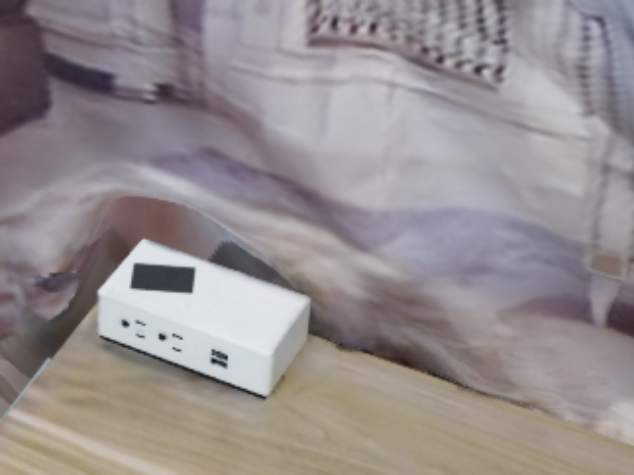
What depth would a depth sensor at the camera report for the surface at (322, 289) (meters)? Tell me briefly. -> Roughly 1.29 metres.
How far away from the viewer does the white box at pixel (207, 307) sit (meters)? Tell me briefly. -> About 1.27 metres.
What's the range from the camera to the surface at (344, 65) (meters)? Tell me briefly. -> About 1.17 metres.
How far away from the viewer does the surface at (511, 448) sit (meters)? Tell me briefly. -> Somewhere near 1.25 metres.
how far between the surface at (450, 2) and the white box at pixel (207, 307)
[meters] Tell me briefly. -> Approximately 0.30 metres.
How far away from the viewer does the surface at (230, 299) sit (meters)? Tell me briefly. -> Approximately 1.27 metres.
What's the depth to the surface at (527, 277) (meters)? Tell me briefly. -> Roughly 1.24 metres.
